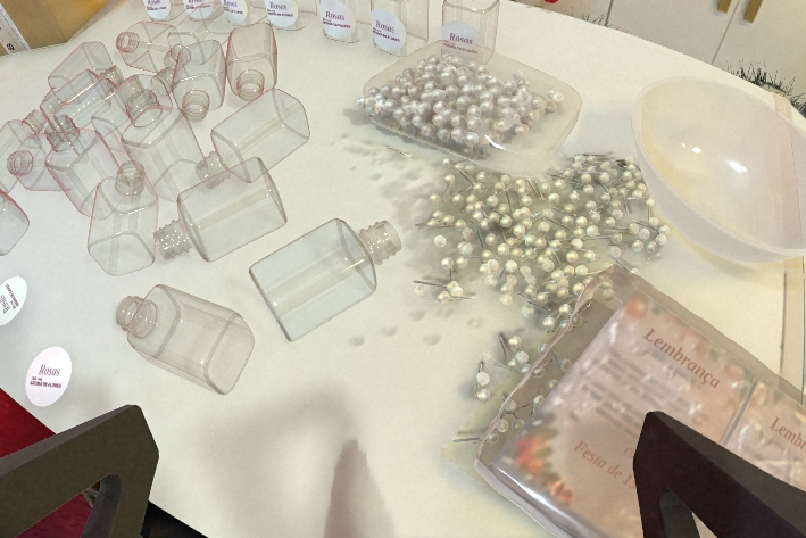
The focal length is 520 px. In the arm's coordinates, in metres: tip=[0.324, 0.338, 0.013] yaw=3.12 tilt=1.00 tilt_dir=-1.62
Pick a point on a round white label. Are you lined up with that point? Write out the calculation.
Round white label: at (15, 294)
Going straight down, the gripper lands at: (404, 504)
Offset right in the picture ~ -0.215 m
Offset up in the picture ~ 0.086 m
Picture right, in the arm's axes = (cos(yaw), sin(yaw)) = (cos(3.12), sin(3.12)) = (-1.000, 0.022)
Picture up, in the arm's axes = (-sin(yaw), cos(yaw)) = (-0.022, -1.000)
Move = offset right * picture right + offset up * picture up = -0.215 * (-1.000, 0.022) + 0.086 * (-0.022, -1.000) = (0.213, -0.091) m
Target = tip + move = (0.324, 0.338) + (0.213, -0.091) = (0.537, 0.247) m
Distance to move = sqrt(0.213**2 + (-0.091)**2) = 0.232 m
Lined up (within 0.02 m)? 0.232 >= 0.02, so no
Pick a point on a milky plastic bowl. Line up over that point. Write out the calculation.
Milky plastic bowl: at (756, 213)
Going straight down, the gripper lands at: (404, 504)
Offset right in the picture ~ 0.182 m
Offset up in the picture ~ 0.140 m
Picture right, in the arm's axes = (cos(yaw), sin(yaw)) = (cos(3.12), sin(3.12)) = (-1.000, 0.022)
Picture up, in the arm's axes = (-sin(yaw), cos(yaw)) = (-0.022, -1.000)
Move = offset right * picture right + offset up * picture up = 0.182 * (-1.000, 0.022) + 0.140 * (-0.022, -1.000) = (-0.185, -0.136) m
Target = tip + move = (0.324, 0.338) + (-0.185, -0.136) = (0.139, 0.202) m
Distance to move = sqrt((-0.185)**2 + (-0.136)**2) = 0.230 m
Lined up to begin with (within 0.02 m)? 0.230 >= 0.02, so no
